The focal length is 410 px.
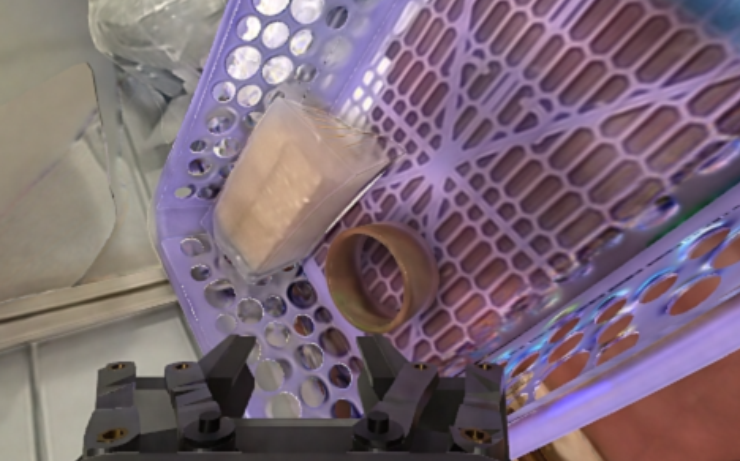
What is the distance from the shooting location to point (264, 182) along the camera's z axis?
35.6 cm

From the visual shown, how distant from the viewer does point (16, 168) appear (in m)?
0.329

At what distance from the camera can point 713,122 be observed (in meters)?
0.239

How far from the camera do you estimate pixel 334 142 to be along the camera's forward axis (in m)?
0.326

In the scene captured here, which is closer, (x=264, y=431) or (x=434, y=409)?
(x=264, y=431)

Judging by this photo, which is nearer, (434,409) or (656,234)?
(434,409)

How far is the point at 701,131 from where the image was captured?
243 millimetres

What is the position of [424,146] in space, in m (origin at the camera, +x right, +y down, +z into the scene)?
(0.041, -0.074, 0.340)

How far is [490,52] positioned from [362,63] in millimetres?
118

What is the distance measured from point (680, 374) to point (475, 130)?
0.656 feet

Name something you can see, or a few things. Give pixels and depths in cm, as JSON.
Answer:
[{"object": "purple plastic basket", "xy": [527, 194], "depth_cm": 30.1}, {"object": "plastic-wrapped package", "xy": [309, 150], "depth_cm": 32.7}, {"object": "tape roll", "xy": [345, 251], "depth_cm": 37.1}]

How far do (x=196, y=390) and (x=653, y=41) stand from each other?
0.289 m

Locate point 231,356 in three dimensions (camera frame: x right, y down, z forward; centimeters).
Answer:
(-5.5, 4.6, 15.9)

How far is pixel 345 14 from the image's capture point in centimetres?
33.8

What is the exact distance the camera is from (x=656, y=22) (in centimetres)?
24.2

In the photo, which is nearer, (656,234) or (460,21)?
(656,234)

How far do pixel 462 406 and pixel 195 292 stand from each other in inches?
13.05

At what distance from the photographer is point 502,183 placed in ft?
1.016
